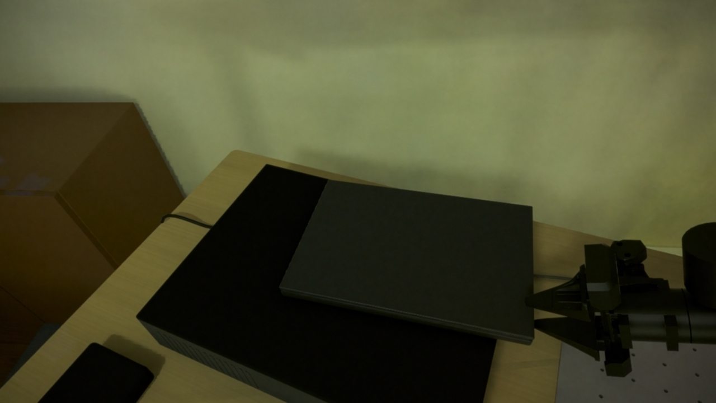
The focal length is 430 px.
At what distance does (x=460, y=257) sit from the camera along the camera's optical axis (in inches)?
24.02

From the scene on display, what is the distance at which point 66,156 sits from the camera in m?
1.26

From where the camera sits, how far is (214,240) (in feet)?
2.29

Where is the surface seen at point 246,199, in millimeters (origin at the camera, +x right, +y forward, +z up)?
(-199, 760, 4)

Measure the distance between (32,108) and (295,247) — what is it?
53.40 inches

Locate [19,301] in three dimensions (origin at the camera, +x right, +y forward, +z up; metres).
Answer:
(-1.315, 1.654, -0.391)

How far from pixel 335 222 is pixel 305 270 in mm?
99

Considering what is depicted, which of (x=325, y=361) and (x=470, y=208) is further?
(x=470, y=208)

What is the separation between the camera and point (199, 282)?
25.23 inches

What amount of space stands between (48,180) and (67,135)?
219 mm

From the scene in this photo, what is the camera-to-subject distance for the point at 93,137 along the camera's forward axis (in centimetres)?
131.5

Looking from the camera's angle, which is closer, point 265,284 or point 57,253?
point 265,284

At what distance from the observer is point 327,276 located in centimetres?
60.4

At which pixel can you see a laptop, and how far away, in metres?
[479, 274], 0.587 metres

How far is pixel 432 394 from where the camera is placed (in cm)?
50.2

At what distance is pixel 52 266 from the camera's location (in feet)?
4.64

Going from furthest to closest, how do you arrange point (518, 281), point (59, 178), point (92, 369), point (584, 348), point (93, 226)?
point (93, 226)
point (59, 178)
point (92, 369)
point (518, 281)
point (584, 348)

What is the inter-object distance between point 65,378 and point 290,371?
34.1 cm
